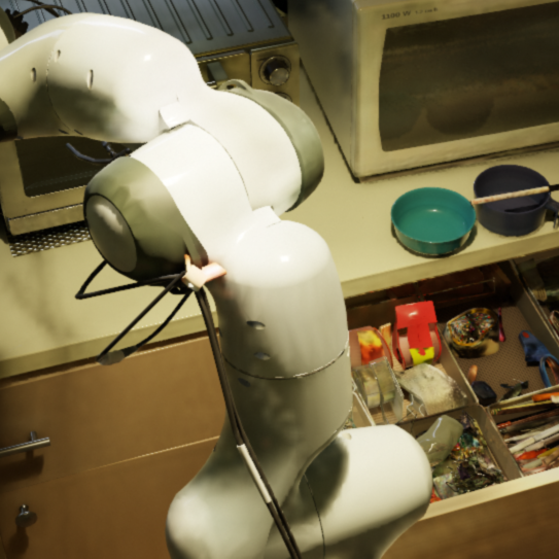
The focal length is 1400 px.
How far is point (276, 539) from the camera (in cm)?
124.0
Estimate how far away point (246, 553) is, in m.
1.237
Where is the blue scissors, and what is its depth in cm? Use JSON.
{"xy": [534, 348], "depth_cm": 203.8}
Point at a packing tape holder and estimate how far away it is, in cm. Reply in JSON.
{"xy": [424, 321], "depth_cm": 199.4}
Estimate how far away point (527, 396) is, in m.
1.948
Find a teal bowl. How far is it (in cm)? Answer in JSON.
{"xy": [444, 223], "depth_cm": 196.8}
